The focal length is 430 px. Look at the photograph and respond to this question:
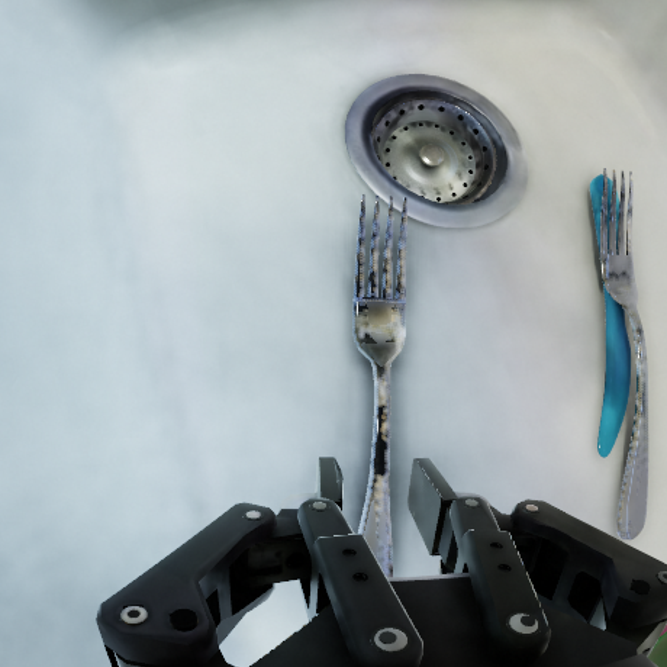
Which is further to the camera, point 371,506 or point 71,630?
point 371,506

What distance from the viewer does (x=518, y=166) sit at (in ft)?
0.77

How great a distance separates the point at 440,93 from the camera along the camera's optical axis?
0.24 meters

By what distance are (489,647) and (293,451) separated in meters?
0.14

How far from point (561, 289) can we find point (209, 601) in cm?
22.4

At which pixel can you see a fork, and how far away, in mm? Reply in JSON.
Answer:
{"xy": [382, 328], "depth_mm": 205}

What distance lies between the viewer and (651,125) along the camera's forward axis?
0.24 m

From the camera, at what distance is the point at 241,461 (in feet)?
0.63

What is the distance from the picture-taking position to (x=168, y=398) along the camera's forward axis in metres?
0.19

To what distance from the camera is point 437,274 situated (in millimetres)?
215

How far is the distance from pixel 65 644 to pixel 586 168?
0.35m

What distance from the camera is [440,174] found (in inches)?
10.25

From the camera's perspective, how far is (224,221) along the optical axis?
21.3cm

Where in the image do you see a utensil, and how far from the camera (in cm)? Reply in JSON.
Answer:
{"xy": [618, 395], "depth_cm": 20.5}

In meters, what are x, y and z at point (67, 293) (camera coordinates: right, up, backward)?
(-0.109, 0.019, -0.154)

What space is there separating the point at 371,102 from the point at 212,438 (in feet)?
0.69

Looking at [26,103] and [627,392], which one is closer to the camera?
[26,103]

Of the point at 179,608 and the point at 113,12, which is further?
the point at 113,12

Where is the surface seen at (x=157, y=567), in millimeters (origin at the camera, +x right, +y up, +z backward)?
(-38, -50, -78)
